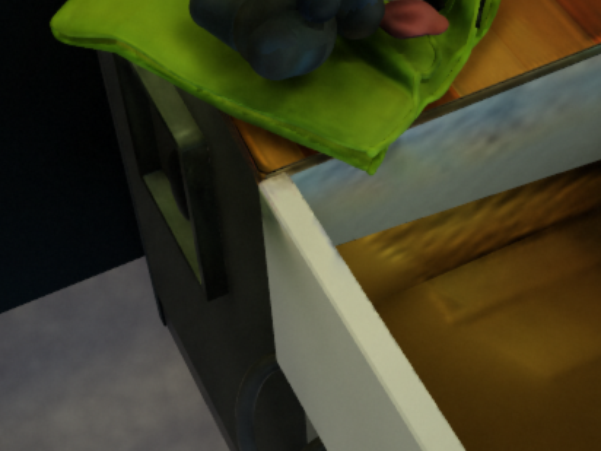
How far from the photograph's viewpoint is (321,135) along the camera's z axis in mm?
404

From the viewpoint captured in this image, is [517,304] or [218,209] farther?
[218,209]

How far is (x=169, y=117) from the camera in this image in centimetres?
57.3

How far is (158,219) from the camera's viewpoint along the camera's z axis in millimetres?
808

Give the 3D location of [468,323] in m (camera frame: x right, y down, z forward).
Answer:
(0.068, 0.039, 0.482)

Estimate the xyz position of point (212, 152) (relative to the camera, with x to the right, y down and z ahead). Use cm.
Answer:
(-4.1, -3.4, 56.3)

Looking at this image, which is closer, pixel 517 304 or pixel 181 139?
pixel 517 304

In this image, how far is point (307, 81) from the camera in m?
0.423

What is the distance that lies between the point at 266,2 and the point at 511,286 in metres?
0.166

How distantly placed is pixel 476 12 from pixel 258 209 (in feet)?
0.437

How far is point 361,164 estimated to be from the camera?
0.406m

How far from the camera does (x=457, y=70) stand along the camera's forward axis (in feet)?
1.418

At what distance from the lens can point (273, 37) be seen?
1.238 ft

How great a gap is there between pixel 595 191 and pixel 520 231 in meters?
0.038

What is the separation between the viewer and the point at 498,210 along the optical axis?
1.597ft

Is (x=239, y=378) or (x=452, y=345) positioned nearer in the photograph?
(x=452, y=345)

